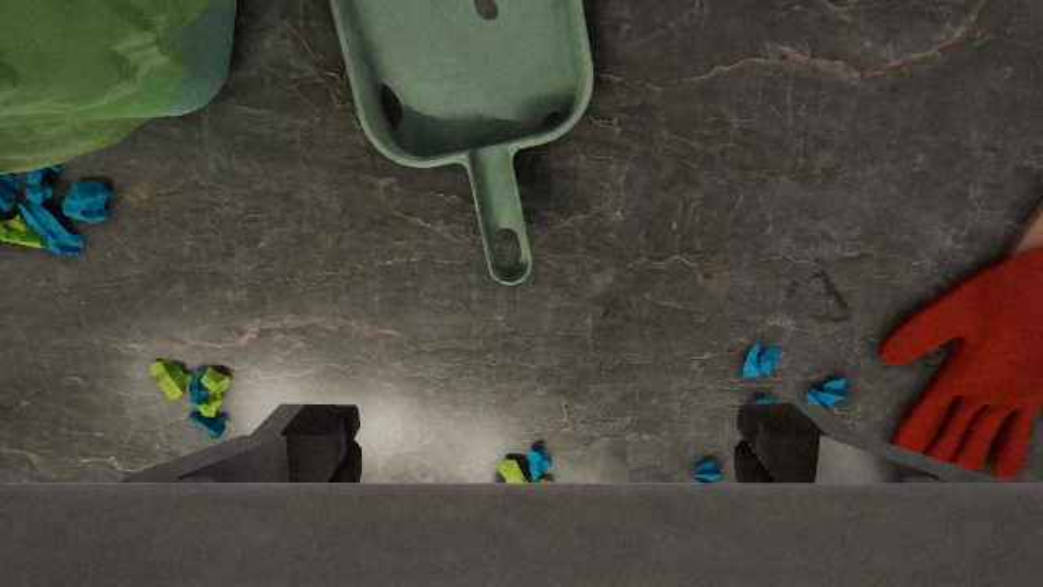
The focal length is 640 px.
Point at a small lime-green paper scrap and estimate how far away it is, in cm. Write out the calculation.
Location: (167, 379)
Edge pixels: (160, 362), (184, 392)
Size in the image = √((184 − 160)² + (392 − 362)²) = 38 px
Physical size ≈ 2.7 cm
Distance from the camera = focal length × physical size ÷ size in the image = 640 × 2.7 ÷ 38 = 45.5 cm
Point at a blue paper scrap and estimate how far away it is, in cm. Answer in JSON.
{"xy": [833, 390], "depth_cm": 44.4}
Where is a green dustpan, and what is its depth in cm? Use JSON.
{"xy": [523, 77], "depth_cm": 39.4}
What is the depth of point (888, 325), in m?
0.443
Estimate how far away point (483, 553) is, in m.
0.063
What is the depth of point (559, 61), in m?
0.392
